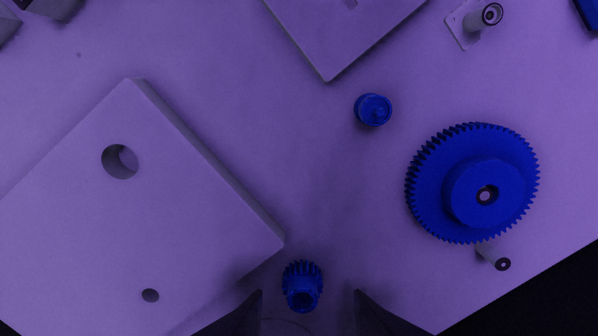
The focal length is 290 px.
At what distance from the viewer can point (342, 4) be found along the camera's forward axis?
0.122 metres

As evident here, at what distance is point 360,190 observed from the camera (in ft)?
0.504

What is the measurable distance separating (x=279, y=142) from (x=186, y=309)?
10.3 cm

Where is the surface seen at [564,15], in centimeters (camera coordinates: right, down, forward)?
(11.9, -6.8, 13.1)

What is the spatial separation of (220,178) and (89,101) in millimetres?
74

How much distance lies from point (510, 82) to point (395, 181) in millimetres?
71

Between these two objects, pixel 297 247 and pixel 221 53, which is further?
pixel 297 247

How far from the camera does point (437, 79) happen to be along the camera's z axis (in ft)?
0.454

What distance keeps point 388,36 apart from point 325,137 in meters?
0.054

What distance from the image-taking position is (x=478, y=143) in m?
0.137

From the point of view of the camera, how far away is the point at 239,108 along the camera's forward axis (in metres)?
0.142

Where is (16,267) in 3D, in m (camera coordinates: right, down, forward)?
(-0.145, 0.051, 0.150)

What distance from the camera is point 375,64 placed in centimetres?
13.7

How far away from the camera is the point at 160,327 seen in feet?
0.528

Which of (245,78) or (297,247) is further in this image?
(297,247)

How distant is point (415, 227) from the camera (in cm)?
16.0
